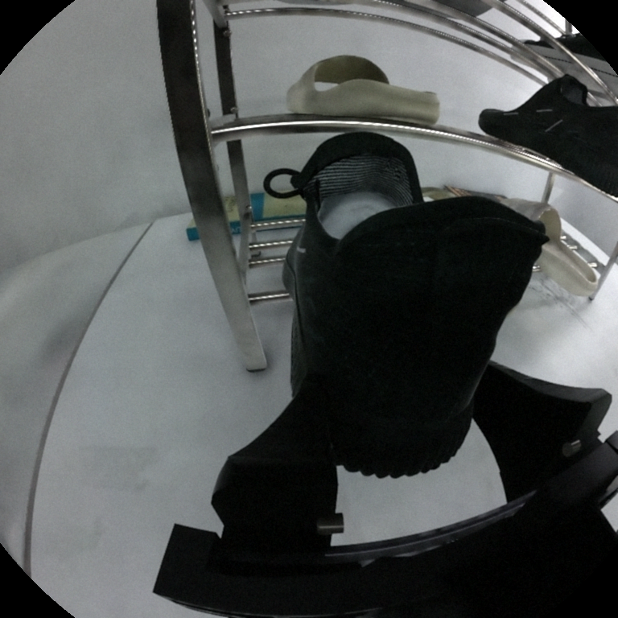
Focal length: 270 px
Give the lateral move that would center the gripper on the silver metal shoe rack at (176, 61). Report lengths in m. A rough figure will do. Left by 0.11 meters.
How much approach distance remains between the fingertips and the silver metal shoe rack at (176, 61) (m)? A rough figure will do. 0.02 meters.
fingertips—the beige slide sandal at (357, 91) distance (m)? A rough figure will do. 0.20 meters.
